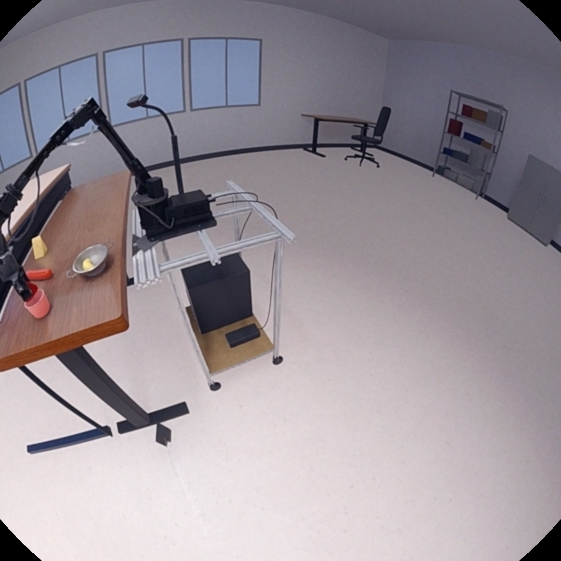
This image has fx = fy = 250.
At what distance from the camera does the silver metal colander at [99, 252] appear? Approx. 531 mm.
Estimate the real-world distance between the silver metal colander at [99, 252] and the point at [217, 344]. Approx. 623 mm.
which one is more distant the point at [217, 344] or the point at [89, 241] The point at [217, 344].
